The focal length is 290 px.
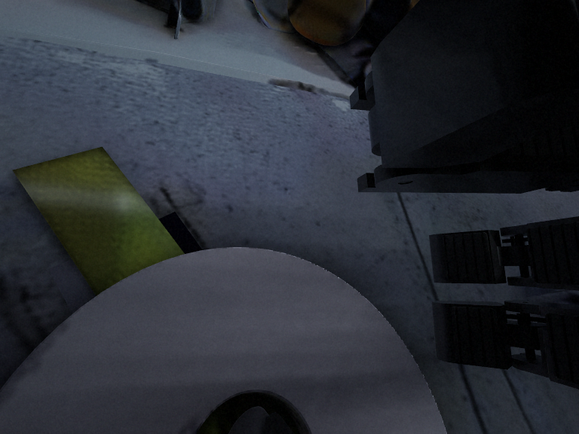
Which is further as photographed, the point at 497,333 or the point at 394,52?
the point at 497,333

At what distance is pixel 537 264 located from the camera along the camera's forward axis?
4.22 inches

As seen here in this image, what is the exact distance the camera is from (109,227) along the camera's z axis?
0.12 m

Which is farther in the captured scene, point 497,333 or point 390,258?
point 390,258

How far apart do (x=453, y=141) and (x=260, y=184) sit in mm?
132

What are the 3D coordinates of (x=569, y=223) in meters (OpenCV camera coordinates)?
(0.095, 0.002, 0.098)

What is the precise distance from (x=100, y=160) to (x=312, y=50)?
0.30m

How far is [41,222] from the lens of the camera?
12.0cm

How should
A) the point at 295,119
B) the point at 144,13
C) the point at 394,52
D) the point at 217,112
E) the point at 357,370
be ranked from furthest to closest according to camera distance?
the point at 144,13
the point at 295,119
the point at 217,112
the point at 357,370
the point at 394,52

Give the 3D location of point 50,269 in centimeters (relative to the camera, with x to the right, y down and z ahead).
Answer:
(-9.1, 2.0, 11.0)

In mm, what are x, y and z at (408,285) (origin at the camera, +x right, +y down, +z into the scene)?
(66, 38, 161)

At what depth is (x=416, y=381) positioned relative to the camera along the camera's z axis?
0.381 feet

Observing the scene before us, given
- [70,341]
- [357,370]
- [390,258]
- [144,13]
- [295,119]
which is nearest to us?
[70,341]

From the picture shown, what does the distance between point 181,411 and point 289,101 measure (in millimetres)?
202

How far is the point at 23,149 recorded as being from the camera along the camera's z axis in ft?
0.44

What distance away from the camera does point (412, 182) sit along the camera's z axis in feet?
0.20

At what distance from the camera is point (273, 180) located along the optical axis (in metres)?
0.17

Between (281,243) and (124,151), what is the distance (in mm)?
95

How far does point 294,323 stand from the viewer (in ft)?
0.37

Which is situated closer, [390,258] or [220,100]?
[390,258]

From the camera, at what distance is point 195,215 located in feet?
0.47

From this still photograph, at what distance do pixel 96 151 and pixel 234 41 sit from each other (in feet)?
0.77

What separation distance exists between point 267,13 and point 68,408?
41.0 centimetres
